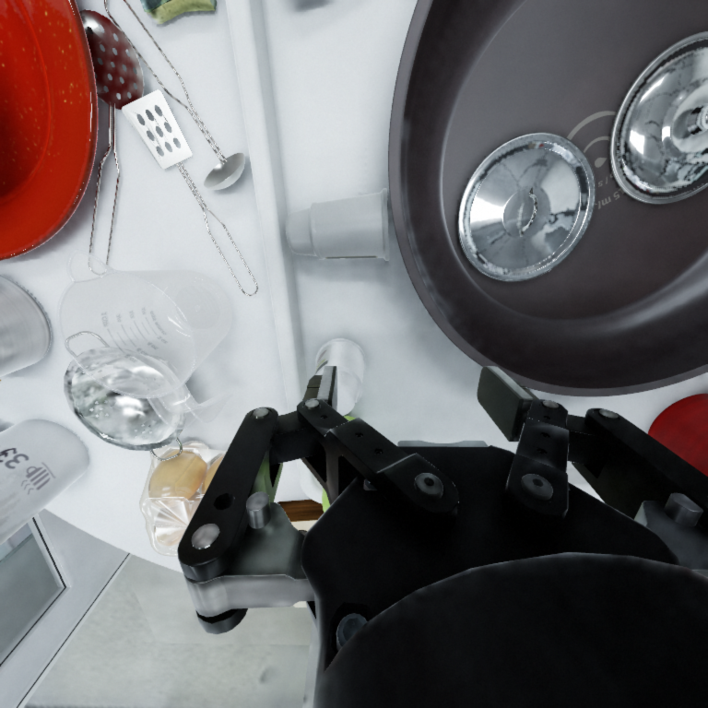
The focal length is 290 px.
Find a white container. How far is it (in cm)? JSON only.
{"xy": [338, 355], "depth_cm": 23.4}
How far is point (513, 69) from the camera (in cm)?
19.0
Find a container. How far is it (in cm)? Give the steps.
Location: (366, 215)
Endpoints: (301, 224), (388, 224)
Apparent size = 388 - 301 = 87 px
Physical size ~ 5.8 cm
Distance from the camera = focal length * physical size / apparent size = 290 * 5.8 / 87 = 19.3 cm
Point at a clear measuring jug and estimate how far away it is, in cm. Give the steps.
Location: (102, 330)
Endpoints: (136, 397), (160, 270)
Apparent size = sqrt((160 - 136)**2 + (397 - 270)**2) = 129 px
Physical size ~ 8.6 cm
Distance from the camera = focal length * physical size / apparent size = 290 * 8.6 / 129 = 19.3 cm
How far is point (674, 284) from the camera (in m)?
0.237
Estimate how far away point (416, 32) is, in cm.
14.3
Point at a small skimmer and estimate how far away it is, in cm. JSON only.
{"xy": [93, 40], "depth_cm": 18.7}
